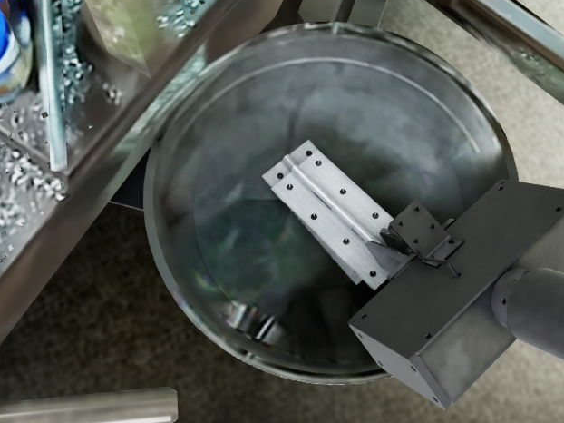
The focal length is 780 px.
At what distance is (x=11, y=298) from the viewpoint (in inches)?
22.39

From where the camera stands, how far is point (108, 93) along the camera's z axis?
564mm

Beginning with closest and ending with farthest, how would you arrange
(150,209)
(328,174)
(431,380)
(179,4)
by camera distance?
(431,380) < (179,4) < (150,209) < (328,174)

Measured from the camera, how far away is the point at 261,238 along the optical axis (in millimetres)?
692

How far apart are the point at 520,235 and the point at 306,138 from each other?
0.274m

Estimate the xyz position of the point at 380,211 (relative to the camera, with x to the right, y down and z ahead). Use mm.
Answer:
(84, 0, 662)

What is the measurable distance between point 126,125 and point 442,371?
28.2cm

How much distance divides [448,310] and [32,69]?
1.107 ft

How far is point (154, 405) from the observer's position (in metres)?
0.483

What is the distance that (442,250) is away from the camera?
529mm

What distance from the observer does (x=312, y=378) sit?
599mm

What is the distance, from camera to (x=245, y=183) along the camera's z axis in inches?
27.76

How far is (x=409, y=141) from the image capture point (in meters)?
0.714

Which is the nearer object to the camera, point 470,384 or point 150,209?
point 470,384

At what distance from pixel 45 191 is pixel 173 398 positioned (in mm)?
169

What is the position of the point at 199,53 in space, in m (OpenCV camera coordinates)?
(-0.063, -0.121, 0.595)
